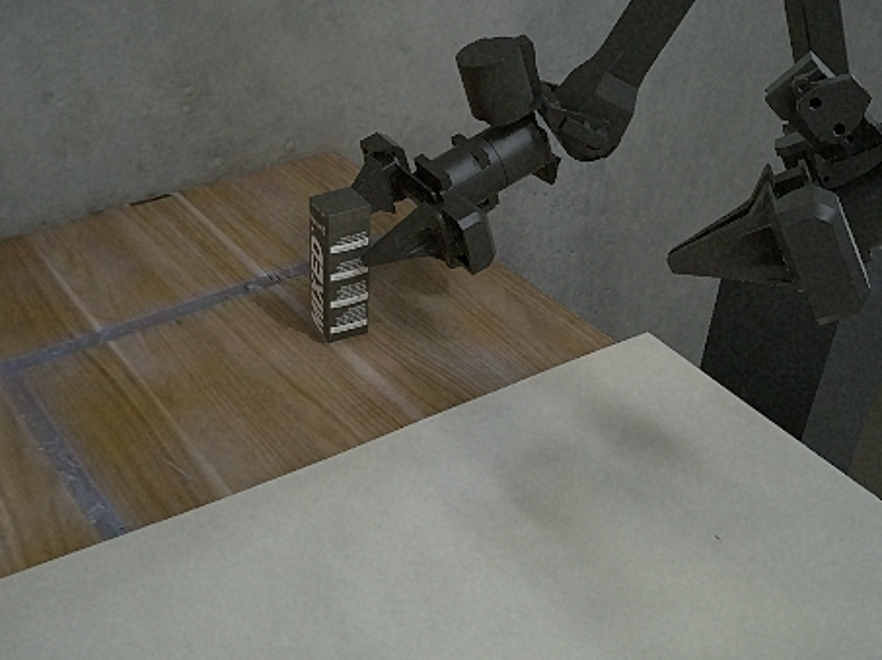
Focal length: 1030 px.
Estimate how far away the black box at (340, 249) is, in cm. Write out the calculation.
Real size ≈ 14.0 cm
Endpoints: (340, 188), (340, 340)
Apparent size = 340 - 188 = 152 px
Distance from the camera = focal length × real size / apparent size = 1030 × 14.0 / 152 = 94.9 cm
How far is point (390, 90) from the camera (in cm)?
129.5
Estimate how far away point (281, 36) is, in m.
1.172
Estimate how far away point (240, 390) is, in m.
0.879
